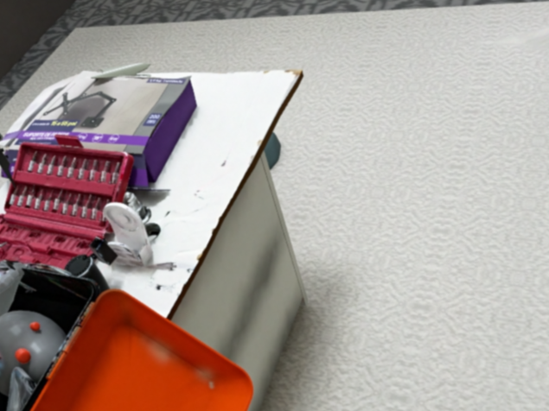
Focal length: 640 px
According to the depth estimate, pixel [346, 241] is 5 ft from the camera.
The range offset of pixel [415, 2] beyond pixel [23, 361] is 5 ft.
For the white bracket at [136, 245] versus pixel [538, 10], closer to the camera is the white bracket at [136, 245].
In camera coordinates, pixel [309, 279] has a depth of 5 ft.
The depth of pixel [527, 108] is 6 ft.
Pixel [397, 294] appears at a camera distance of 5 ft.
